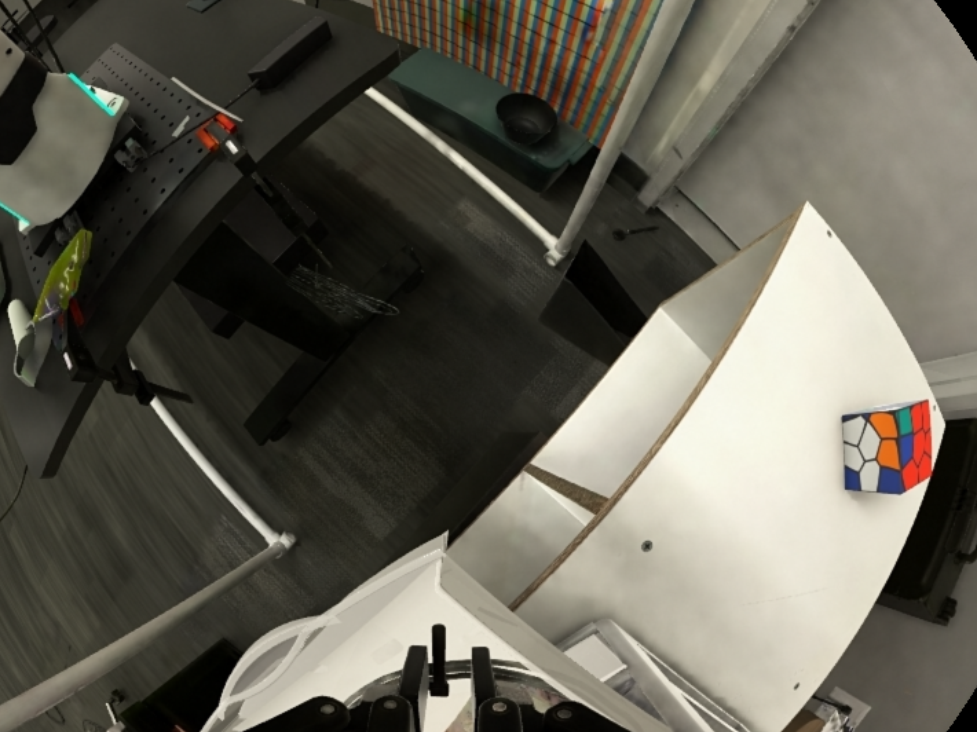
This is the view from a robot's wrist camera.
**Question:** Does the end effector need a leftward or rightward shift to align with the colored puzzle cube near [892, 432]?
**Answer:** right

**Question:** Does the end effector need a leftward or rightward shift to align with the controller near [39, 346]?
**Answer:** left

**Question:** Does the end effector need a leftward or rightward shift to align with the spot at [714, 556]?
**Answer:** right

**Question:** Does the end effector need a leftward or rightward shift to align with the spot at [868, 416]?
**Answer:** right

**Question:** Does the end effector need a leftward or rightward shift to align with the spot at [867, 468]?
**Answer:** right

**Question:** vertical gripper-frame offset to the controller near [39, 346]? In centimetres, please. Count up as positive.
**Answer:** +15.5

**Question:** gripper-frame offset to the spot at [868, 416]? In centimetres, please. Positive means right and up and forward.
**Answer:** +28.7, +9.2, +4.1

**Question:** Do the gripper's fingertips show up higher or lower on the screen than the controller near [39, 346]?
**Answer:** lower

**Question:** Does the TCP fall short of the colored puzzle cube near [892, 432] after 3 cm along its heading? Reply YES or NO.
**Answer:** NO

